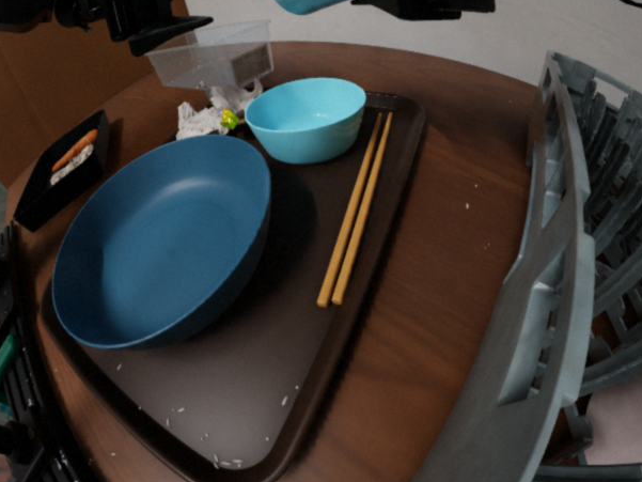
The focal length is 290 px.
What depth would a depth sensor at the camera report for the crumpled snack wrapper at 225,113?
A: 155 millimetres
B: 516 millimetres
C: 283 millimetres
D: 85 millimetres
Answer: C
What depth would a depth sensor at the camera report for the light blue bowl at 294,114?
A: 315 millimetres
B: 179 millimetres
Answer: A
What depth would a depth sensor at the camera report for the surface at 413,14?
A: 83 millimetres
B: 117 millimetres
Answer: B
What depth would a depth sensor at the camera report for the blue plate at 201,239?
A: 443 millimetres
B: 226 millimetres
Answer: B
